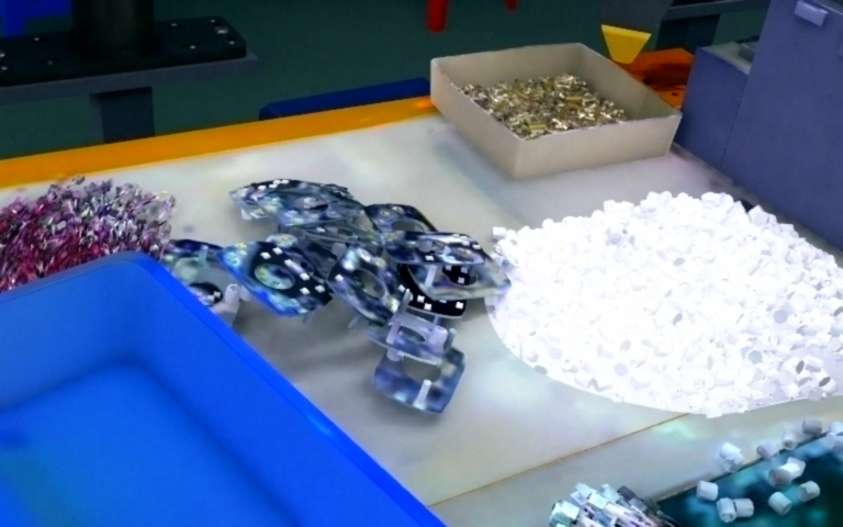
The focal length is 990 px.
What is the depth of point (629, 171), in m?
0.75
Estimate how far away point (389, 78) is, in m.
2.62
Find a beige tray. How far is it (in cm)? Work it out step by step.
Pixel: (555, 152)
Edge pixels: (451, 123), (660, 95)
Size in pixels = sqrt((660 - 451)^2 + (123 - 95)^2) = 211 px
Physical size ≈ 16.8 cm
Distance from the camera = focal length * physical size / size in pixels = 990 * 16.8 / 211 = 78.8 cm
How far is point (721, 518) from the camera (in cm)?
47.3
